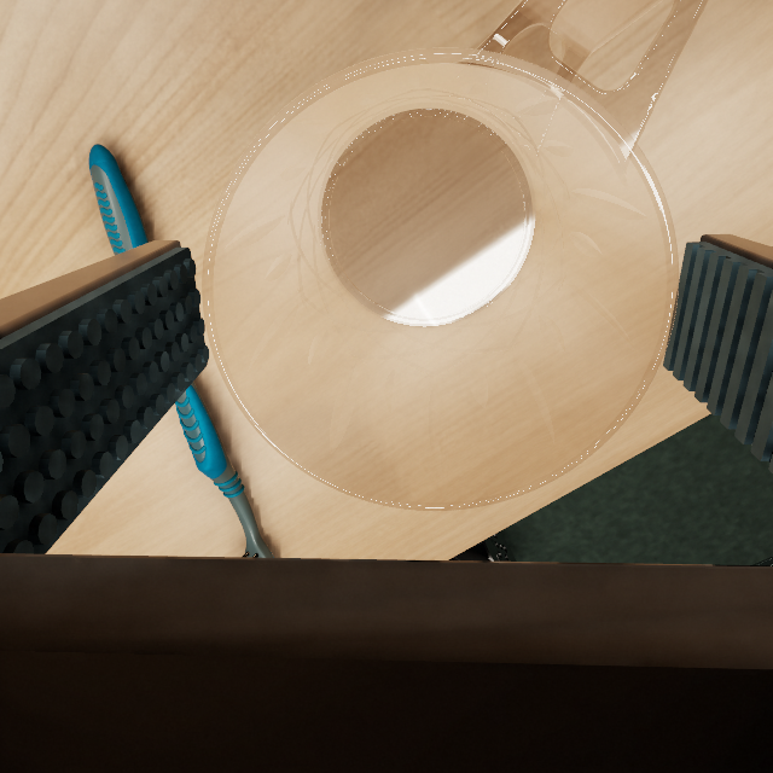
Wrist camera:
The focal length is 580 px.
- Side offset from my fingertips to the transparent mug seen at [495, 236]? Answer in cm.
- Around 2.2 cm to the right.
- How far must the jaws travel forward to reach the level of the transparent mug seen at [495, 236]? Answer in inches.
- 3.0 in from the fingertips.
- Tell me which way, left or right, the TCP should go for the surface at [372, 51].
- Left!
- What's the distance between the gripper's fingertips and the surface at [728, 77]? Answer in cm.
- Roughly 12.4 cm.
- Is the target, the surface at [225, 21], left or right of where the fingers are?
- I'd say left.
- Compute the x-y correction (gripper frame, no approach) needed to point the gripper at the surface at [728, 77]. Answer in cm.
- Move 8.5 cm to the right and 4.1 cm up.
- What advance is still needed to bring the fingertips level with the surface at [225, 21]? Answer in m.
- About 0.080 m along the axis.
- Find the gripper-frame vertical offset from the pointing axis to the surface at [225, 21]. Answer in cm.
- In the gripper's own frame, the vertical correction needed to align with the surface at [225, 21] is 5.6 cm up.
